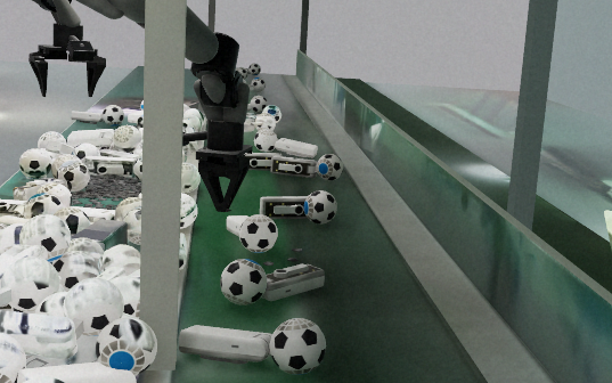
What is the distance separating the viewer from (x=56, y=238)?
1.16 meters

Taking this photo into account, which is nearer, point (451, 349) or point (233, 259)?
point (451, 349)

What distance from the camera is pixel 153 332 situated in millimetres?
952

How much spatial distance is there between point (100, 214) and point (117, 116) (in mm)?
1144

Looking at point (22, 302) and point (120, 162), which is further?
point (120, 162)

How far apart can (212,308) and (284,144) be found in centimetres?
117.6

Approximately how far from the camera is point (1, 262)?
3.558 feet

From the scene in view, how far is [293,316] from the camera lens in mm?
1173

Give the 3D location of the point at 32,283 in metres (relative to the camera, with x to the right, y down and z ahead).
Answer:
(-0.309, 0.104, 1.012)

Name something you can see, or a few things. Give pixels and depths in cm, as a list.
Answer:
- white soccer-patterned gadget [293, 349]: 95.7 cm

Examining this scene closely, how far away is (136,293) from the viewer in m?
1.09

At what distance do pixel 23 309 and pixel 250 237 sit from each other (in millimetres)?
459

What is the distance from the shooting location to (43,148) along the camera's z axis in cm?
207.5

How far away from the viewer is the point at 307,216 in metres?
1.64

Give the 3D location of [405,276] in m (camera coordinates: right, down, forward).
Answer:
(0.159, 0.136, 1.365)

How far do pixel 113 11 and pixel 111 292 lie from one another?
0.36 m

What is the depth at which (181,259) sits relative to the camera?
1.28 meters
